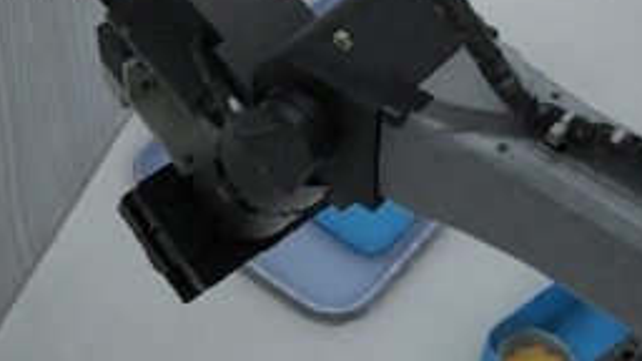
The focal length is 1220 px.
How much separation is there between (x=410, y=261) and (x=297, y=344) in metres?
0.11

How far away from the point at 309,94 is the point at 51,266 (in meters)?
0.50

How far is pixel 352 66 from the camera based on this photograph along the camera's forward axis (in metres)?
0.45

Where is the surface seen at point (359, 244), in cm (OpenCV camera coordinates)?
(2.9, 4.8, 93.1)

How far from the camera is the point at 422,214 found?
0.47 m

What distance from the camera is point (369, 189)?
0.47 metres

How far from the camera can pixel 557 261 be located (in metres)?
0.44

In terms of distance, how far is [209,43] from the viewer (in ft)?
1.70

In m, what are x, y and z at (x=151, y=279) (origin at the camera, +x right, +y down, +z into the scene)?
(-0.126, 0.073, 0.906)

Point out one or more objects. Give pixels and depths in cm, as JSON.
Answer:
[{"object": "paper cup", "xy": [547, 339], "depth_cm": 86.6}]

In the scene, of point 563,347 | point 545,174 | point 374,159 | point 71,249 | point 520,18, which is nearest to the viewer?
point 545,174

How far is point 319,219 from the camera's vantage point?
0.94 meters

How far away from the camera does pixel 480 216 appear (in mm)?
448

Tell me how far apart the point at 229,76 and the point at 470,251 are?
465 millimetres

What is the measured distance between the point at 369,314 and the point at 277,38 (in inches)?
16.39

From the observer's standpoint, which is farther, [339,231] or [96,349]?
[339,231]

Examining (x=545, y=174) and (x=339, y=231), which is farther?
(x=339, y=231)

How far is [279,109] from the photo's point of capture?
0.46m
